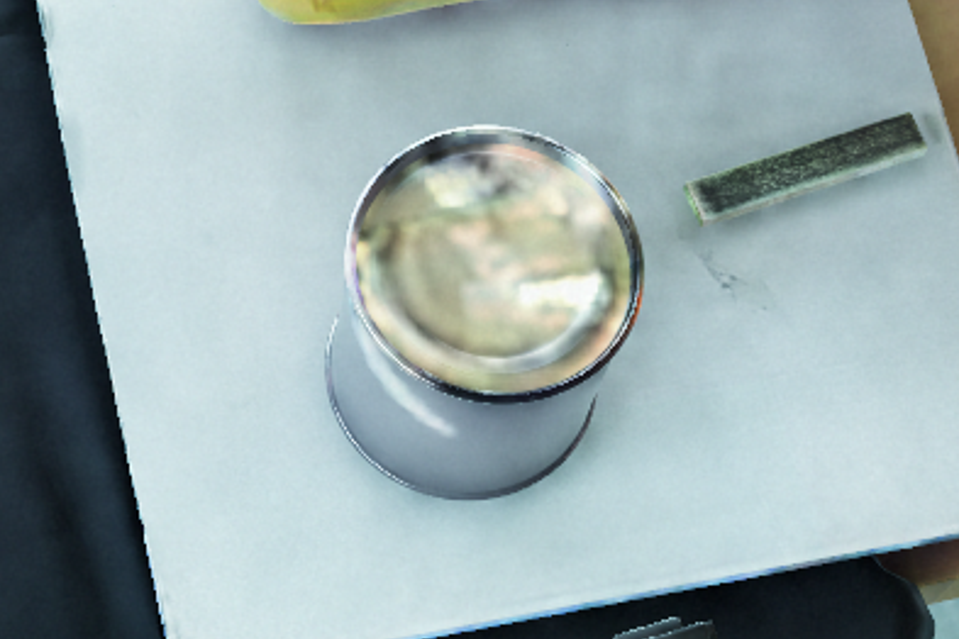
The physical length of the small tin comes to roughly 0.08 m.
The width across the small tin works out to 0.06 m.
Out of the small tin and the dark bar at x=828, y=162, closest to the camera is the small tin.
